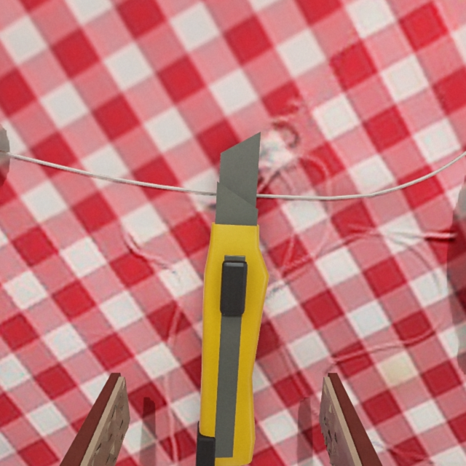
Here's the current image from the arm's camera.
1. What move in the plane at right angles to the fingers makes the tool tip face the string @ <328, 198> head-on (centimetres)? Round it.
right 5 and up 7
2. Relative distance to fingertips: is the yellow utility cutter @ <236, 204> or the surface at <233, 432> closer?
surface at <233, 432>
3. For this frame, decide whether the end effector is aligned with the surface at <242, 172> to within 4 centimeters. True or false?
false
4. How far does the arm still need to advance before the fingertips are even with the string @ <328, 198> (centimetres)? Round it.
6
